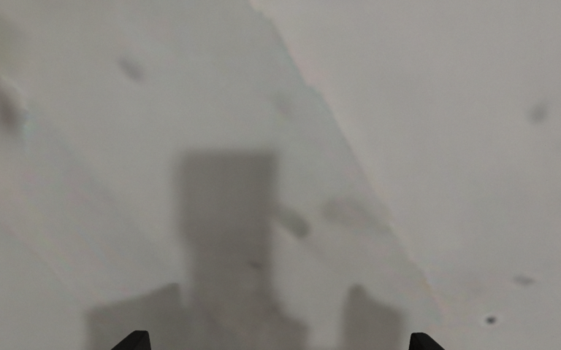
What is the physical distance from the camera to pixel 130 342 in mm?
96

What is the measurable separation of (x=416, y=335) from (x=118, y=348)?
0.06m

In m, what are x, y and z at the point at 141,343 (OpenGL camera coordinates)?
(-0.028, -0.034, -0.098)

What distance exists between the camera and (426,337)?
98 millimetres

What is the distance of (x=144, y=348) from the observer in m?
0.10

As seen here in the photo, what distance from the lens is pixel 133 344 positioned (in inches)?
3.72

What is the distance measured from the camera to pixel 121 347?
93 mm

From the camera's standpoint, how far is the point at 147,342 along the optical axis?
0.10 m

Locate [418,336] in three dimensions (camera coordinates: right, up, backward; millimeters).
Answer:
(28, -33, -99)

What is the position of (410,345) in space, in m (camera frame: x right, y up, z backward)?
(0.027, -0.036, -0.102)

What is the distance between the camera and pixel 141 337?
9.8 cm

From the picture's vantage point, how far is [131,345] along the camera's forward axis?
0.09m

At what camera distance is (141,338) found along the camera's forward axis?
98 millimetres
